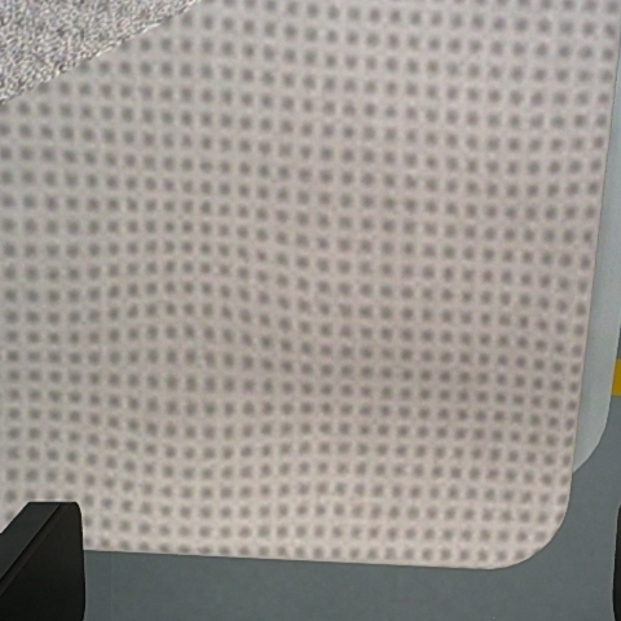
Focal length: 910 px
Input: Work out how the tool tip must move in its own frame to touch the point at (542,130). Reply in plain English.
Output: Travel 7.4 centimetres right, 6.8 centimetres up and 21.3 centimetres forward.
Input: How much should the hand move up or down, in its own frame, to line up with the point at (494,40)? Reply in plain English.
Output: Approximately 10.2 centimetres up.
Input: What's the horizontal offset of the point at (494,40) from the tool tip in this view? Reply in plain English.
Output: 5.4 centimetres right, approximately.
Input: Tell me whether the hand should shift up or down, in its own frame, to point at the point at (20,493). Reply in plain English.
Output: In the gripper's frame, the vertical direction toward the point at (20,493) is down.
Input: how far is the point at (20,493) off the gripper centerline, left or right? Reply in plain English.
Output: That's 13.8 centimetres left.
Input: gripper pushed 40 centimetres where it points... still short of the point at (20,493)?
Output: no
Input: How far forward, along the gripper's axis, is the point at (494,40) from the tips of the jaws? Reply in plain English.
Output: Still 21.3 centimetres.
